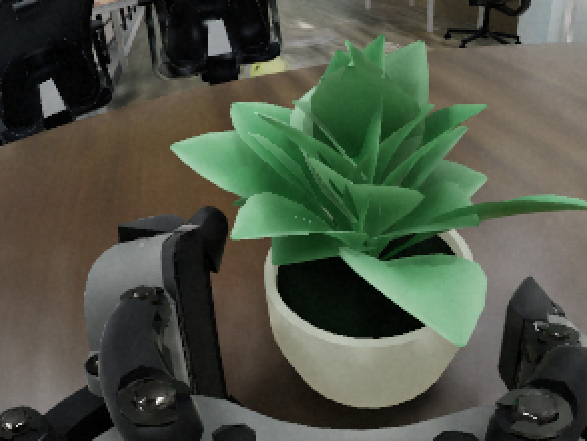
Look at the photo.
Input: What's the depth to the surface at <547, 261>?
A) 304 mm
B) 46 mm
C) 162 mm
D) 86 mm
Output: C)
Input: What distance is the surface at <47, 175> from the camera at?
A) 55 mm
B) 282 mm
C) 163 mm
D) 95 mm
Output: B)
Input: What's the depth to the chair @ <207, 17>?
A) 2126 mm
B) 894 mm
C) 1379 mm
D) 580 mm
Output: C)
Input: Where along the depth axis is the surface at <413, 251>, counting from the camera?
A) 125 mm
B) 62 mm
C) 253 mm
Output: A)
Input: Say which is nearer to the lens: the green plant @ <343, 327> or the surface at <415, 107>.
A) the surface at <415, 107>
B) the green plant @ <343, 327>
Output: A)
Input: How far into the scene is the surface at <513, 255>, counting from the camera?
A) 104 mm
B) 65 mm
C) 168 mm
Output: C)
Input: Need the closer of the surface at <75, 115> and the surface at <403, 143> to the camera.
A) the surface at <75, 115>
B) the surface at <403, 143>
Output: B)
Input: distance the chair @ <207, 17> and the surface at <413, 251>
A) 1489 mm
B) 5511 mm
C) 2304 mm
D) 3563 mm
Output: A)
